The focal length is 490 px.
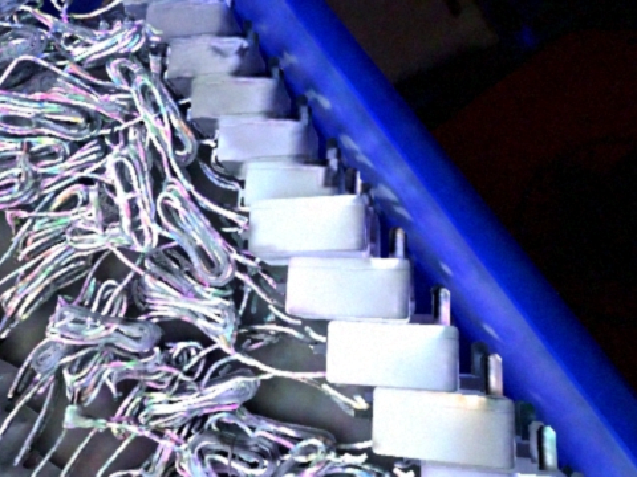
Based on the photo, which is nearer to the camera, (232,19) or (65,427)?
(65,427)

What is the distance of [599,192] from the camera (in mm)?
601

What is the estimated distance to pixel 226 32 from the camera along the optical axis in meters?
0.302

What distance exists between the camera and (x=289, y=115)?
0.890 ft

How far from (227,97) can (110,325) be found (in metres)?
0.143

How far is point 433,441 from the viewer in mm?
190

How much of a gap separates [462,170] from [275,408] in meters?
0.601

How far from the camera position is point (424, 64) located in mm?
896

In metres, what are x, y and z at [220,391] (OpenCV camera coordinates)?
(-0.049, 0.077, 0.247)

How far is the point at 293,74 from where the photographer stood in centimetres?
29.7

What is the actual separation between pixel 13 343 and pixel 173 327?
113 millimetres

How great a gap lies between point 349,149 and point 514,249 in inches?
4.73

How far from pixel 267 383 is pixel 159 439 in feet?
0.207

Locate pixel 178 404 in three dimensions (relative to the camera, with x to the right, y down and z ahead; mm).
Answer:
(-71, 85, 248)

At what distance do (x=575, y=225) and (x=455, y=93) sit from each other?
37.0 centimetres

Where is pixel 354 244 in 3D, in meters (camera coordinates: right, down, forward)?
(0.015, 0.003, 0.212)

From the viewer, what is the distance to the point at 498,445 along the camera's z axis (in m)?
0.186

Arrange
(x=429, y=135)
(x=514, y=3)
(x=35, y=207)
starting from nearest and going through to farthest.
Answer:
(x=429, y=135), (x=35, y=207), (x=514, y=3)

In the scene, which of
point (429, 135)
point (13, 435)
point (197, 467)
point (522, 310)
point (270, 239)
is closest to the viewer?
point (522, 310)

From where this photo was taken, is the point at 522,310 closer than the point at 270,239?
Yes

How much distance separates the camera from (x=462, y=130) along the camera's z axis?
2.611ft

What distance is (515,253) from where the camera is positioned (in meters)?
0.179

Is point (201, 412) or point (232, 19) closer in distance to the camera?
point (201, 412)
